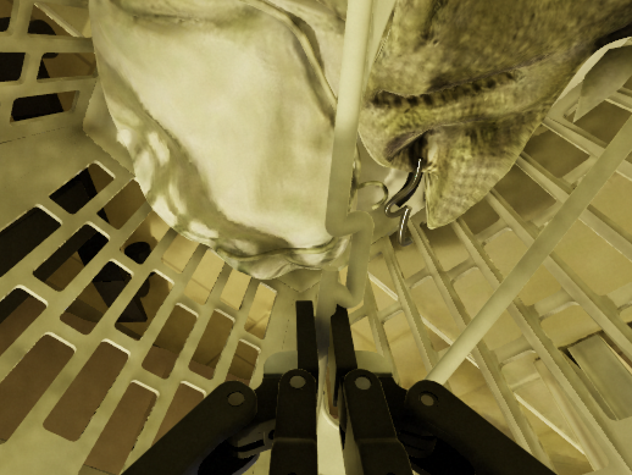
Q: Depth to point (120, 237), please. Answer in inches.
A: 11.8 inches
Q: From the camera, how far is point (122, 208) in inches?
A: 32.1 inches
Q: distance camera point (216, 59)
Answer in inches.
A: 8.7 inches
